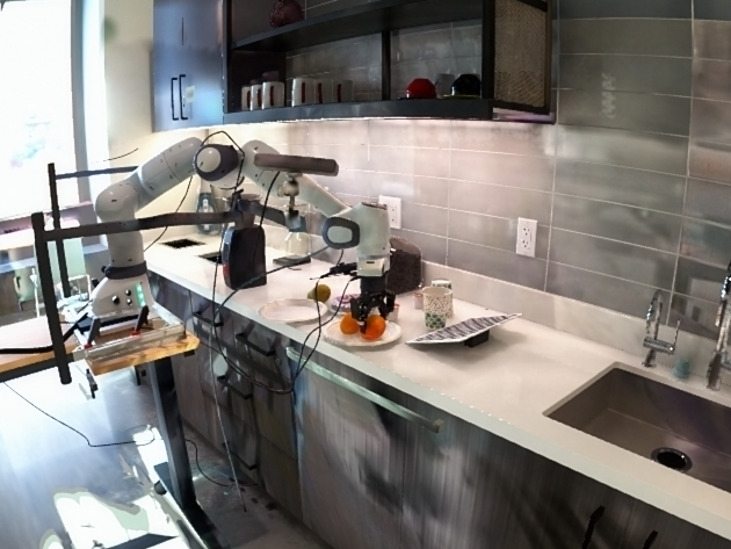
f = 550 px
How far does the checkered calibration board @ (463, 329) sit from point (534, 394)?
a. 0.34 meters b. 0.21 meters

a

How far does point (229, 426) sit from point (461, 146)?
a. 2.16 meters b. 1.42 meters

b

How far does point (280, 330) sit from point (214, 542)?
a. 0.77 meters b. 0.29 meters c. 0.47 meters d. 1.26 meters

a

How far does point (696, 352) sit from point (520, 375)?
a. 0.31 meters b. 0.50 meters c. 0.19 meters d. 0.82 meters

b

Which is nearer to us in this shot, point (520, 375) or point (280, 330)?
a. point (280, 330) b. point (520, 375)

b

